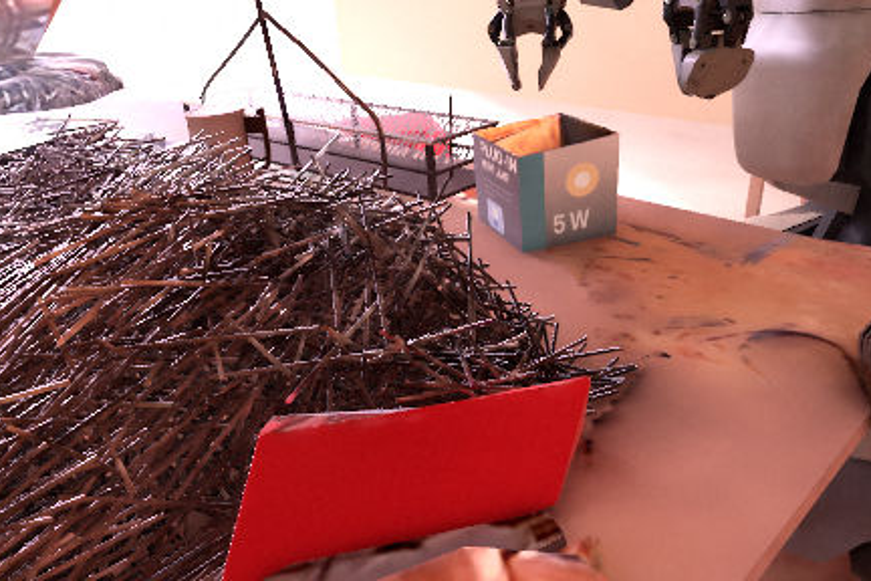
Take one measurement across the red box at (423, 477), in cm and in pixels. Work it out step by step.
True size ≈ 19.1 cm
Endpoints: (242, 501), (572, 459)
Size in pixels = √((572 - 242)² + (501 - 459)²) = 333 px
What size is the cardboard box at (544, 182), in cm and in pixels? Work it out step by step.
True size ≈ 17.3 cm
Endpoints: (476, 188), (618, 176)
Size in pixels = √((618 - 476)² + (188 - 176)²) = 143 px
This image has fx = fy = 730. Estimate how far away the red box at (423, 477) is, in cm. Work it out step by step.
Depth = focal length × true size / size in pixels = 730 × 19.1 / 333 = 41.9 cm
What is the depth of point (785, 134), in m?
0.873
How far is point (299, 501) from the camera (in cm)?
39.1
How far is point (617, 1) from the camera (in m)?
0.517
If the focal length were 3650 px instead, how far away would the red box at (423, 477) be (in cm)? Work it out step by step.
Depth = focal length × true size / size in pixels = 3650 × 19.1 / 333 = 209.4 cm
